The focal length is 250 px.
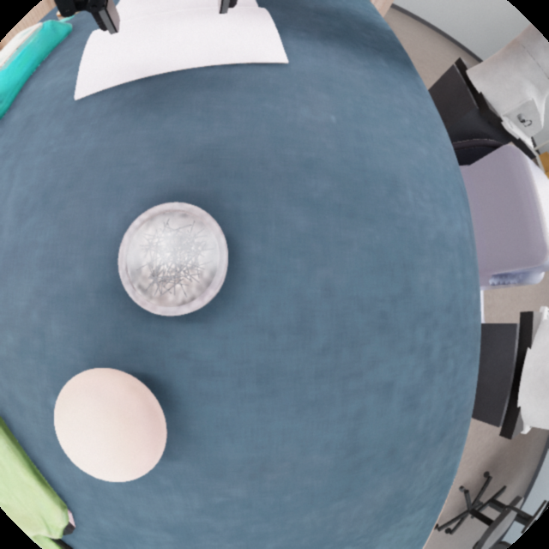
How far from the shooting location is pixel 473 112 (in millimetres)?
272

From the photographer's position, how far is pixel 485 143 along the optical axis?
0.28 meters

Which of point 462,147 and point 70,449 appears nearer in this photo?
point 70,449

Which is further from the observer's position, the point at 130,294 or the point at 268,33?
the point at 268,33

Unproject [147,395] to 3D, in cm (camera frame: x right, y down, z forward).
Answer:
(-6.3, 6.0, 10.2)

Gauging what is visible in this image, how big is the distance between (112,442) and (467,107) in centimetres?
59.1

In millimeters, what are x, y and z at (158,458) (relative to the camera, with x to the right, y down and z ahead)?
(-58, 91, 90)

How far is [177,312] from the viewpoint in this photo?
118 millimetres

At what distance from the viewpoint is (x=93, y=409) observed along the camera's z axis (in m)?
0.07

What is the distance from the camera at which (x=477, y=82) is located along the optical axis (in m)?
0.24

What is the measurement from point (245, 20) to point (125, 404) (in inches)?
13.54

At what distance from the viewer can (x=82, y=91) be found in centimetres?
13.7

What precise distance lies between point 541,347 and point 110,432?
408 millimetres

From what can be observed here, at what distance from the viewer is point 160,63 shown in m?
0.15

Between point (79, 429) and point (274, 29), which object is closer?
point (79, 429)

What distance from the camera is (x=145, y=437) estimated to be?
0.08 meters

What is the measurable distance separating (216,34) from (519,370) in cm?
51.9

